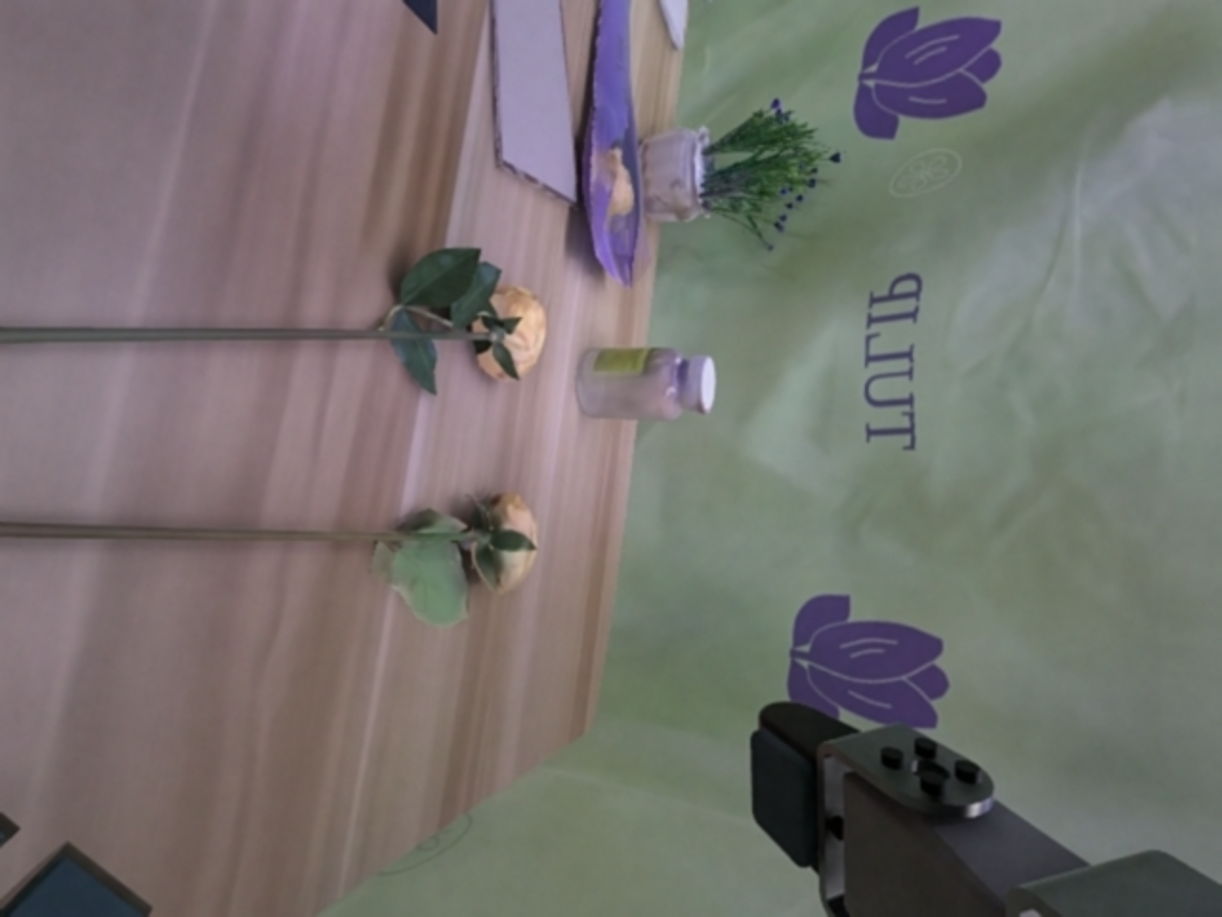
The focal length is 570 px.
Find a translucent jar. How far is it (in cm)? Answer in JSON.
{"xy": [596, 388], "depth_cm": 50.1}
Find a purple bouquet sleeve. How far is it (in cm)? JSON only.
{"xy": [615, 107], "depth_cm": 49.2}
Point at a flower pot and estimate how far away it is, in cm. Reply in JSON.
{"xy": [674, 180], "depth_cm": 59.4}
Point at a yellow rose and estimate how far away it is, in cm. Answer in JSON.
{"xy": [497, 321], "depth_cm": 36.2}
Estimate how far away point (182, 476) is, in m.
0.219
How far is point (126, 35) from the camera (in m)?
0.193
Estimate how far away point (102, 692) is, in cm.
20.0
